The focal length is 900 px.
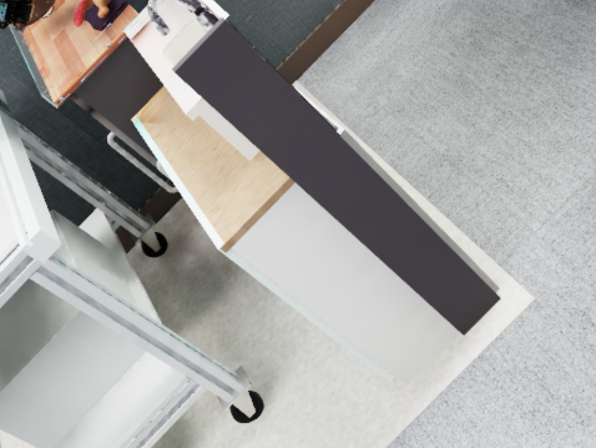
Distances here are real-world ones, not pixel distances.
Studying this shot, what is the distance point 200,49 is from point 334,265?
0.391 metres

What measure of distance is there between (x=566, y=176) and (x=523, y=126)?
6.51 inches

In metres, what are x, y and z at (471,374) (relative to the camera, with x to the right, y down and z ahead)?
(0.267, 0.231, 1.382)

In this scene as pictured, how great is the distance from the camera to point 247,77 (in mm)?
1077

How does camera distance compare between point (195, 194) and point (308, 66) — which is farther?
point (308, 66)

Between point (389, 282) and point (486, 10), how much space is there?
2.583 feet

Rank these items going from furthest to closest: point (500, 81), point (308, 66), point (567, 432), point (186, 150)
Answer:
point (308, 66) → point (500, 81) → point (186, 150) → point (567, 432)

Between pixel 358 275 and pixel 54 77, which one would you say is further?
pixel 54 77

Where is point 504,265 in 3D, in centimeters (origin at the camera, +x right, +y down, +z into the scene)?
(33.5, 6.7, 145.8)

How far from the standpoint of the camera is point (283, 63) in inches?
84.50

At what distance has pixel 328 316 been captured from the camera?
1.319 metres

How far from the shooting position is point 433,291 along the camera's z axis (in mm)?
1359

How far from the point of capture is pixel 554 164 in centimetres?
150.8

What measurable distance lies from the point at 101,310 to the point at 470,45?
0.926m

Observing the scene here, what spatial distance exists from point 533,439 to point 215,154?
60.9cm

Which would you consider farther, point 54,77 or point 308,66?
point 308,66

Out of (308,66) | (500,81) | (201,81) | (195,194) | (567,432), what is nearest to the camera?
(201,81)

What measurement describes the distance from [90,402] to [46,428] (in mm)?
84

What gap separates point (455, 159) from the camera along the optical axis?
1.670 m

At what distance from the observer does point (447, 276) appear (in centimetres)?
135.5

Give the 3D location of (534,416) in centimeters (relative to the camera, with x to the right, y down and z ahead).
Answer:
(33.5, 27.2, 127.4)

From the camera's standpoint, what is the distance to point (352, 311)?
133.3 cm

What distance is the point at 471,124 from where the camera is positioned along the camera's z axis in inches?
66.71
